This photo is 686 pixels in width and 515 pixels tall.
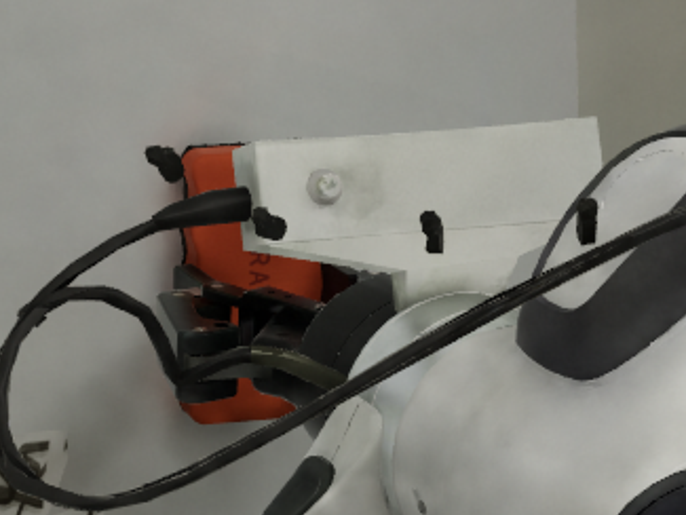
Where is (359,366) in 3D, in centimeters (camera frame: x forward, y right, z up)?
(113.2, 0.6, -3.8)

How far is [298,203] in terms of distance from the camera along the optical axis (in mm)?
1111

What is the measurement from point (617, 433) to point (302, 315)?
0.771 ft

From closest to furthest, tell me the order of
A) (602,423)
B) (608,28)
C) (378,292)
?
(602,423) < (378,292) < (608,28)

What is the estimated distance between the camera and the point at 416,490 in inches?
42.93

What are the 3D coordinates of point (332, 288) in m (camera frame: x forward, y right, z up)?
(1.305, -0.004, -0.012)

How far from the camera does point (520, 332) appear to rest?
42.03 inches

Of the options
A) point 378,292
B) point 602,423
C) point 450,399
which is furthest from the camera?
point 378,292

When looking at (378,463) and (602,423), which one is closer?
(602,423)

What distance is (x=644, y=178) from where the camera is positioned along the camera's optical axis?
41.61 inches

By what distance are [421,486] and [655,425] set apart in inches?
4.37

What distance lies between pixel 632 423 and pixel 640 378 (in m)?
0.018

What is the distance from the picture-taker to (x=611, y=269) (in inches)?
40.75

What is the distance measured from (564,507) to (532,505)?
0.015m

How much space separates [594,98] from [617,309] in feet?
1.772

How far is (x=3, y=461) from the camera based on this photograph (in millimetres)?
1074

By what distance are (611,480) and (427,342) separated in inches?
2.86

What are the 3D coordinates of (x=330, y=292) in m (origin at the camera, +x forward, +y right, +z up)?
(1.307, -0.005, -0.014)

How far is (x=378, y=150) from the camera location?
112.6cm

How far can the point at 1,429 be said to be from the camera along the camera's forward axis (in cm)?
108.1

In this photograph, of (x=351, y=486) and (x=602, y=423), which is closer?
(x=602, y=423)

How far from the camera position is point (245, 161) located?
1.114 m
